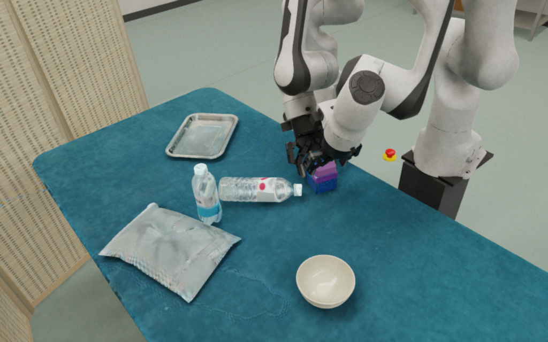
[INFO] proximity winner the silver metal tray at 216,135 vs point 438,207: point 438,207
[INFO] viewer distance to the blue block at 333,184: 41.6 inches
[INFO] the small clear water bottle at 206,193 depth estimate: 36.0 inches
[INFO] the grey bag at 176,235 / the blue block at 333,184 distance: 16.9 inches
